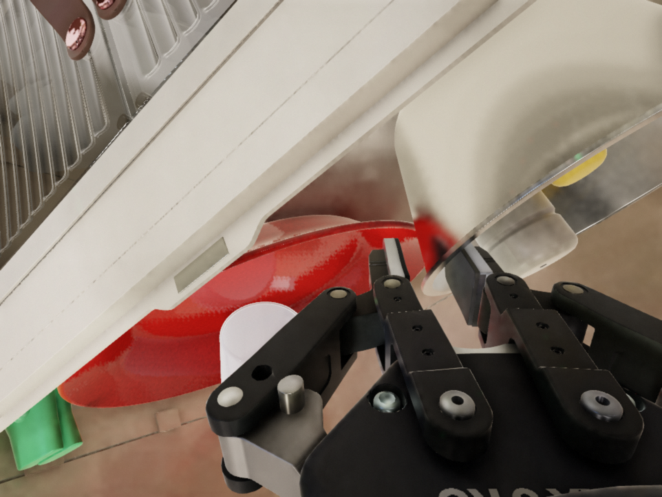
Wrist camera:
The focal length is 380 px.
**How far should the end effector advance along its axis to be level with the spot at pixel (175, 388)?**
8.7cm

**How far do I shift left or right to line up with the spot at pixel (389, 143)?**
Left by 1.1cm

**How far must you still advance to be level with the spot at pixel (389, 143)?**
5.2cm

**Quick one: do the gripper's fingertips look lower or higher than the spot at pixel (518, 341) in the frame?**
Higher

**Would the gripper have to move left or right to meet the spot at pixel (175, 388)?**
Left

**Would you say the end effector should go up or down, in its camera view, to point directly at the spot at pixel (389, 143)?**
Up

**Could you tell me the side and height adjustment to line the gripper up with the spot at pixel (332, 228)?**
Left by 4.0cm, then up by 1.2cm

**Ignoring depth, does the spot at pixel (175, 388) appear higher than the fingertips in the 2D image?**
No

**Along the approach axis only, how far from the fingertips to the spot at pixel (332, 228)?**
0.7cm

